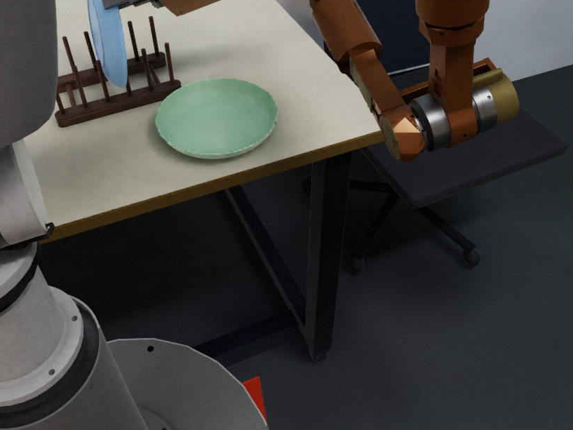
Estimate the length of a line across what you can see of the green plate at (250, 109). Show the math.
Actual size ≈ 19.5 cm
Opposite edges: (154, 118), (277, 118)
Size in pixels = 277 − 154 = 123 px
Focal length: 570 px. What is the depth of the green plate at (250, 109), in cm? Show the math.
Distance from the camera = focal length × actual size ÷ size in pixels = 570 × 19.5 ÷ 123 = 90.4 cm
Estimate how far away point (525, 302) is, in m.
1.509
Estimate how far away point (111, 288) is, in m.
1.598
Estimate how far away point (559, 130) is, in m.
2.006
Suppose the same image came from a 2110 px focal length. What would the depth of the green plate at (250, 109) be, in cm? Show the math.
Distance from the camera = focal length × actual size ÷ size in pixels = 2110 × 19.5 ÷ 123 = 334.5 cm
